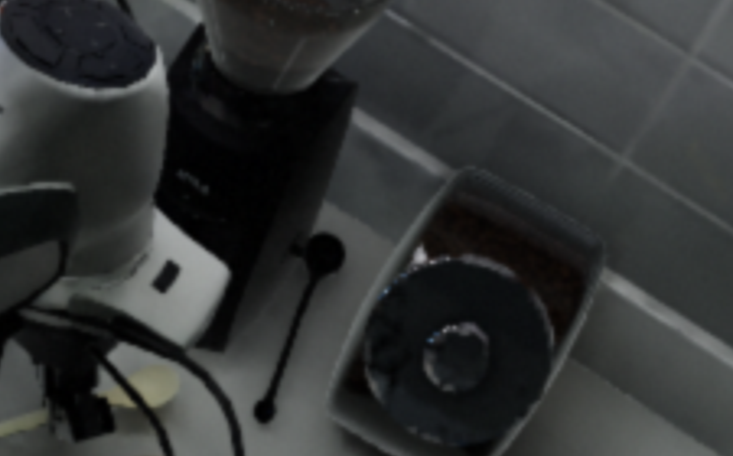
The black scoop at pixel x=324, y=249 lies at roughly 94.2 cm from the camera.
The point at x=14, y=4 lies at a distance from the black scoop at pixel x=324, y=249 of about 47.9 cm.
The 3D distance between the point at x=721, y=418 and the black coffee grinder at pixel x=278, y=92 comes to 47.0 cm.
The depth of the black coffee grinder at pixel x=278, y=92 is 70.9 cm.
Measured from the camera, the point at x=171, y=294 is 59.7 cm away.
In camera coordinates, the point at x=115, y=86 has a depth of 48.4 cm.
